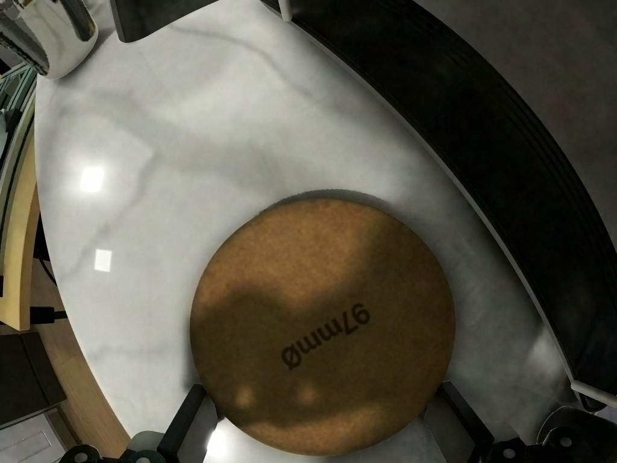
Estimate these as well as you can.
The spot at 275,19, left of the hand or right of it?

left

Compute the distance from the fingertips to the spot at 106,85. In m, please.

about 0.202 metres

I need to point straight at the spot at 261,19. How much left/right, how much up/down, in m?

left by 0.034 metres, up by 0.188 metres

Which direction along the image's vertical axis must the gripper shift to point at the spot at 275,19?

up

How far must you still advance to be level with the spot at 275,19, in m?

about 0.045 metres

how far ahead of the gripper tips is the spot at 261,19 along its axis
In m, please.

about 0.045 metres

